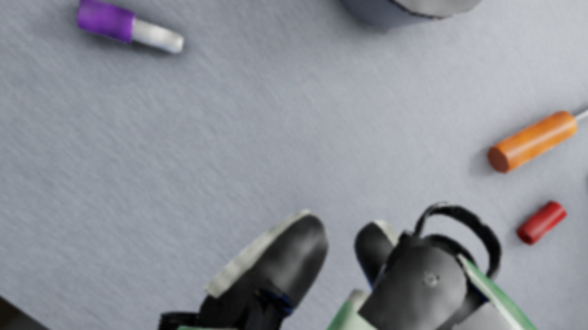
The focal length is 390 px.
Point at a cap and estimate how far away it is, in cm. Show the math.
Position in the image: (547, 222)
Edges: (521, 239), (561, 205)
Apparent span = sqrt((561 - 521)^2 + (239 - 205)^2) = 52 px
Physical span: about 4.1 cm
Distance = focal length * physical span / apparent span = 390 * 4.1 / 52 = 30.7 cm
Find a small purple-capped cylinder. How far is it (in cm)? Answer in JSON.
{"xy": [113, 19], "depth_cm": 18.5}
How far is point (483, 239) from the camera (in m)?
0.10
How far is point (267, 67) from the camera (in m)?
0.23
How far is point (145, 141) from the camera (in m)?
0.21
